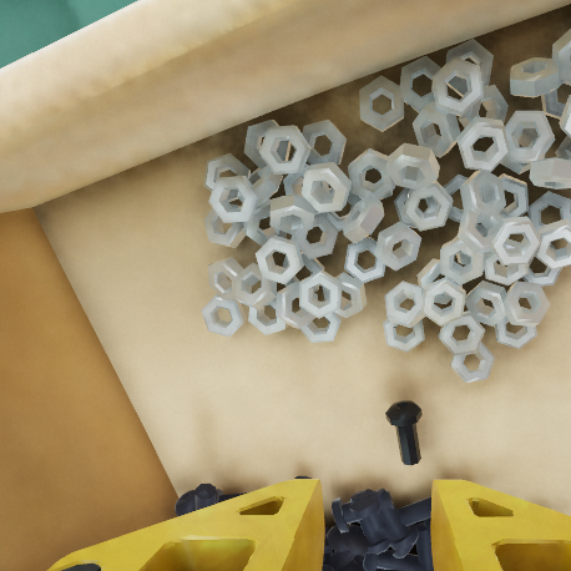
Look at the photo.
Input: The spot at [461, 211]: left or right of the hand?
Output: Right.
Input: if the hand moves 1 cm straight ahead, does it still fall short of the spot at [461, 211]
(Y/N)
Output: Y.
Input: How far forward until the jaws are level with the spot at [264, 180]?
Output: About 2.8 cm.
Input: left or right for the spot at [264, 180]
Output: Left.
